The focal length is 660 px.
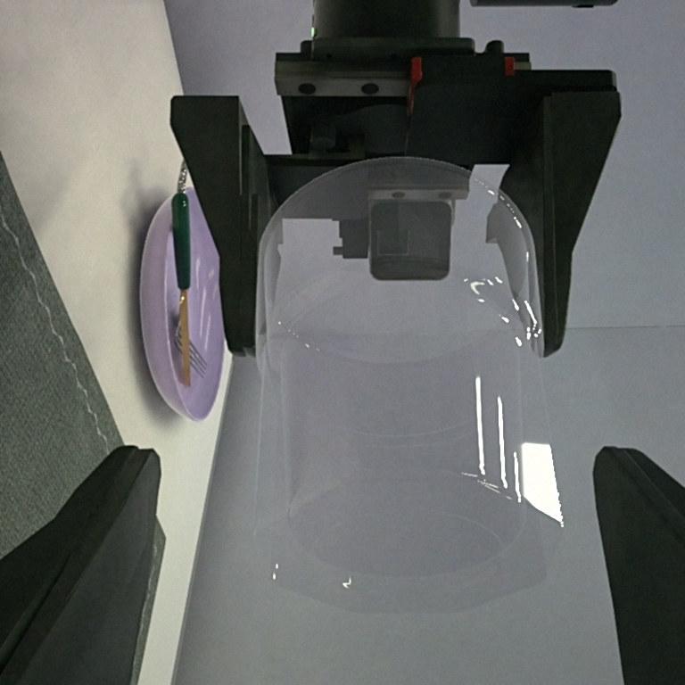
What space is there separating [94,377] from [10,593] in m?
0.333

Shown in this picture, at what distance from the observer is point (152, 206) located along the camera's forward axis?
0.537 meters

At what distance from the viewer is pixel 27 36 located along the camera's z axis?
0.340 meters

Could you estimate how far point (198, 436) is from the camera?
0.667 m

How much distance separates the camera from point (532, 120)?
20.7 cm

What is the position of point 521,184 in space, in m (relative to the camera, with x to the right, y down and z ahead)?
(0.059, -0.053, 0.219)

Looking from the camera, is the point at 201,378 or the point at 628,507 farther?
the point at 201,378

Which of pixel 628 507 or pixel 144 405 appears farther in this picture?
pixel 144 405

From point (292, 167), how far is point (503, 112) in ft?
0.264

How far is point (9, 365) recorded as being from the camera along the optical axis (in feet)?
1.028

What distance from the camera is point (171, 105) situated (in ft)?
0.650

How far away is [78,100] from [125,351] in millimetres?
169

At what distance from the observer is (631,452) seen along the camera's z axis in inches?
5.27

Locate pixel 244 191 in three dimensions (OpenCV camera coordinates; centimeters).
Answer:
(-2.8, -4.4, 19.2)

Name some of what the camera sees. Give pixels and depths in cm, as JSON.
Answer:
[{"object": "clear glass", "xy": [392, 247], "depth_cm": 15.0}, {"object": "knife", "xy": [185, 237], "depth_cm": 48.9}]

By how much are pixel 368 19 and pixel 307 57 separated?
1.43 inches

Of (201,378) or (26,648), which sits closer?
(26,648)

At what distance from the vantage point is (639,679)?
0.121m
